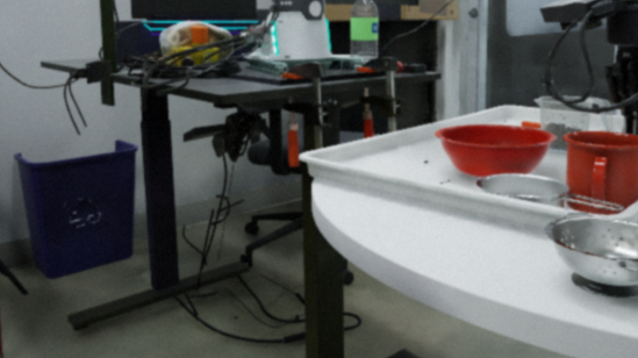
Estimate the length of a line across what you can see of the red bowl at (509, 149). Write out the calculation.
Actual span ≈ 13.6 cm
Edge pixels: (444, 151), (548, 151)
Span in the image = 548 − 444 = 104 px
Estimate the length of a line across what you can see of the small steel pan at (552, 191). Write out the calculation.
Actual span ≈ 16.4 cm
Edge pixels: (480, 177), (622, 206)
Span in the image = √((622 − 480)² + (206 − 177)²) = 145 px
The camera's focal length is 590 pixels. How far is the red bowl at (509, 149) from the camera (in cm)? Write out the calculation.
Distance from the camera = focal length × actual span ÷ span in the image = 590 × 13.6 ÷ 104 = 77.2 cm
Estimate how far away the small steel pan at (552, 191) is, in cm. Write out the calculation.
Distance from the camera = focal length × actual span ÷ span in the image = 590 × 16.4 ÷ 145 = 66.7 cm
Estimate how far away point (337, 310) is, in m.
1.328
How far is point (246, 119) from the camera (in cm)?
120.2
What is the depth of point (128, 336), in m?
1.779
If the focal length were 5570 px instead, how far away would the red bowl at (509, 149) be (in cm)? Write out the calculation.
Distance from the camera = focal length × actual span ÷ span in the image = 5570 × 13.6 ÷ 104 = 728.4 cm
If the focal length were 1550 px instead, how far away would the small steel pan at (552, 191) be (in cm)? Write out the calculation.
Distance from the camera = focal length × actual span ÷ span in the image = 1550 × 16.4 ÷ 145 = 175.3 cm
